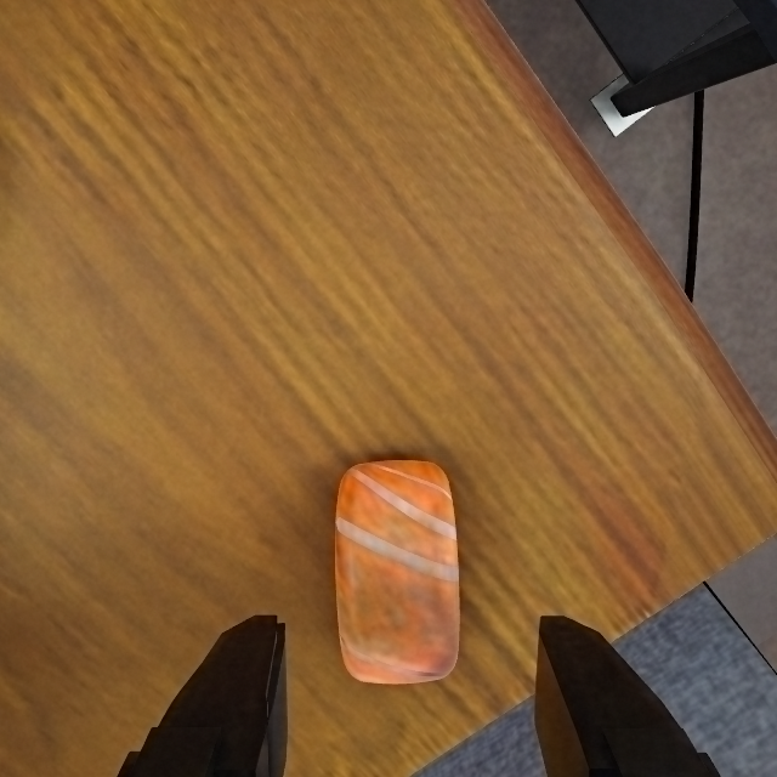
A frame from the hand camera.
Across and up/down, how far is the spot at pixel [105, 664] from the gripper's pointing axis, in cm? Left 8.6cm, then down 3.3cm.
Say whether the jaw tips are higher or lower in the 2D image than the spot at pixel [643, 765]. Higher.
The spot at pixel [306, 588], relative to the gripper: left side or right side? Left.
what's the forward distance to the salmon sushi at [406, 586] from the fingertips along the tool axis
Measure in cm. Approx. 2.1cm.
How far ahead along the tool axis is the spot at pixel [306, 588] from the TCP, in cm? Approx. 5.3cm.
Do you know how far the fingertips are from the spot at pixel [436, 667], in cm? Approx. 2.9cm.
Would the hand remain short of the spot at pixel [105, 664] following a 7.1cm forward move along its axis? No.
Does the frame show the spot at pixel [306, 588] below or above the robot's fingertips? Above.
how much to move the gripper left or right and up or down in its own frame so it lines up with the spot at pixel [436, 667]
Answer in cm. Right 0.7cm, then down 1.5cm.
